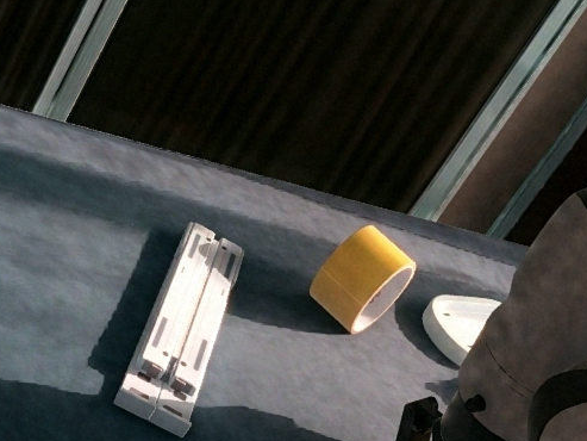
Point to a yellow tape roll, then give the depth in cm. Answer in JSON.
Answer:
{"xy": [374, 262], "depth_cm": 110.6}

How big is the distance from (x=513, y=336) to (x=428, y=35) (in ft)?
2.304

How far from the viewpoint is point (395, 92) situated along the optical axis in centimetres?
144.6

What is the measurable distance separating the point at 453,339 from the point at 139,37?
0.486 m

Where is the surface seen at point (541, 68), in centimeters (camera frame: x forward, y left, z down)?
(146.7, -30.0, -18.4)

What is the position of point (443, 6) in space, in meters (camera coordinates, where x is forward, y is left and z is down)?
(1.390, -0.173, -0.246)

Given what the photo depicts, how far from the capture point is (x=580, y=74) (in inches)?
68.25

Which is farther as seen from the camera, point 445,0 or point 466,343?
point 445,0

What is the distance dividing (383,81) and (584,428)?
2.760ft

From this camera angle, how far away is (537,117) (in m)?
1.695

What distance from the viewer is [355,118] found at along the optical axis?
145.9 centimetres

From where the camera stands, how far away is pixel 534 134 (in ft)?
5.780

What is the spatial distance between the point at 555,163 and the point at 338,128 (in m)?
0.637

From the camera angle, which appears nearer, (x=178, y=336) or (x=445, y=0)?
(x=178, y=336)

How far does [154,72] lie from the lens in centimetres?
137.8

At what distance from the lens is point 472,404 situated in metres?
0.787

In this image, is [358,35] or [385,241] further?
[358,35]

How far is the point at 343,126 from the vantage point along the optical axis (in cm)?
146.3

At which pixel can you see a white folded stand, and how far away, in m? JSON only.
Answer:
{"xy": [169, 360], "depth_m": 0.953}
